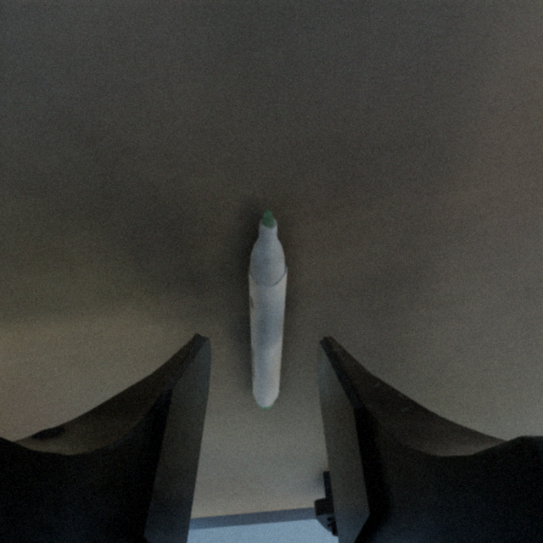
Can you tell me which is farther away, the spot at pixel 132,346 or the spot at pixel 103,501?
The spot at pixel 132,346.
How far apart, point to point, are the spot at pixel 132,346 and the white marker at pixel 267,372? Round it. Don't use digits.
Six centimetres.
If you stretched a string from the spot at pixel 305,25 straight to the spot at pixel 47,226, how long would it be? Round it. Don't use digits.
Nine centimetres.
